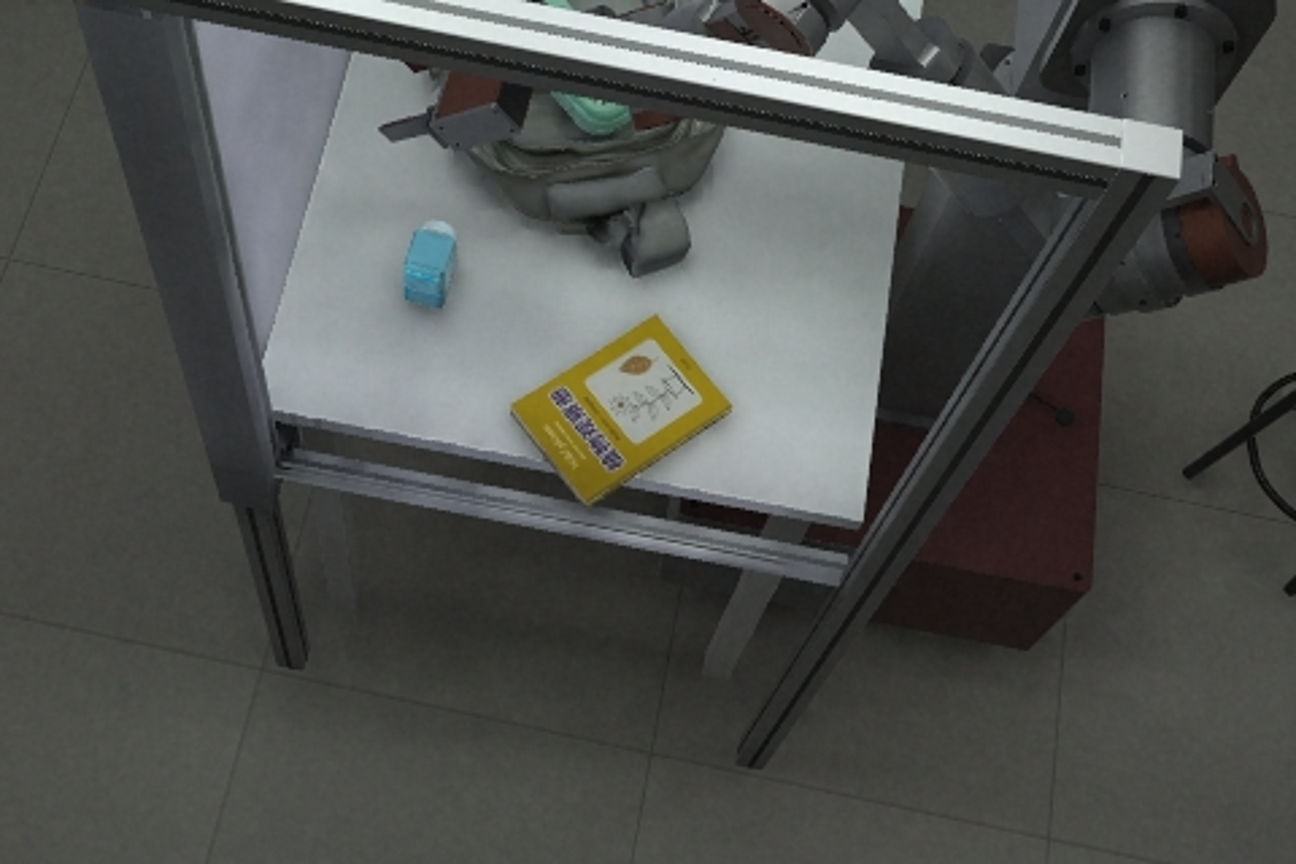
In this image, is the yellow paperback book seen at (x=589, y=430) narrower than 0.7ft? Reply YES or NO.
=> YES
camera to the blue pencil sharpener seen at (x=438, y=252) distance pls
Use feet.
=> 6.2ft
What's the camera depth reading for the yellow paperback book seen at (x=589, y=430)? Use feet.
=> 6.2ft
